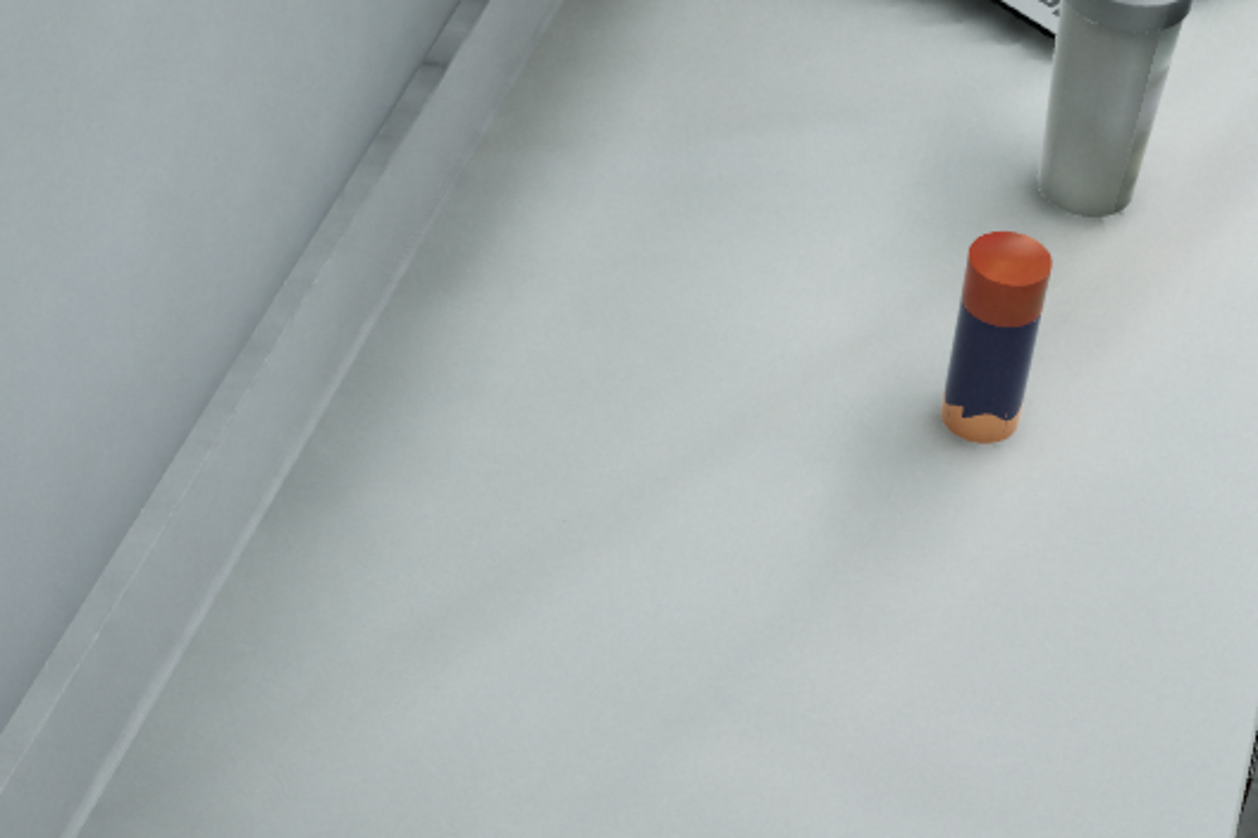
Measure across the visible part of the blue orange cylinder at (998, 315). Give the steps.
Actual size ≈ 14.3 cm
Edges: (973, 441), (1015, 231)
Size in pixels = √((1015 − 973)² + (441 − 231)²) = 214 px
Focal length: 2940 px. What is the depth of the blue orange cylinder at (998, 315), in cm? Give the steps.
Depth = focal length × actual size ÷ size in pixels = 2940 × 14.3 ÷ 214 = 196.5 cm
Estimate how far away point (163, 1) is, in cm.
146.8
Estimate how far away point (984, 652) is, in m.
1.76
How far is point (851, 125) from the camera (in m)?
2.12
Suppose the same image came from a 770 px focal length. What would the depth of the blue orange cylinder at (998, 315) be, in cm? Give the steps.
Depth = focal length × actual size ÷ size in pixels = 770 × 14.3 ÷ 214 = 51.5 cm
